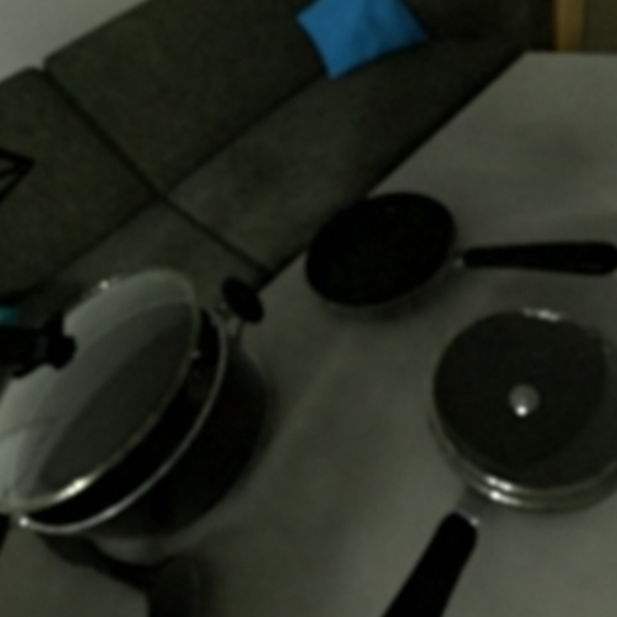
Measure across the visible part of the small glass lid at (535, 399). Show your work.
True span: about 14.7 cm
Endpoints: (535, 307), (535, 508)
Span in the image = 508 - 307 = 201 px
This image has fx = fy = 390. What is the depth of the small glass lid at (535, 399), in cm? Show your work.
Distance = focal length * true span / span in the image = 390 * 14.7 / 201 = 28.5 cm
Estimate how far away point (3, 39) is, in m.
0.913
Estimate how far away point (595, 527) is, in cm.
28.2
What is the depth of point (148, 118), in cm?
96.3
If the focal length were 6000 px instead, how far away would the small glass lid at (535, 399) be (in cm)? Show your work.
Distance = focal length * true span / span in the image = 6000 * 14.7 / 201 = 438.8 cm
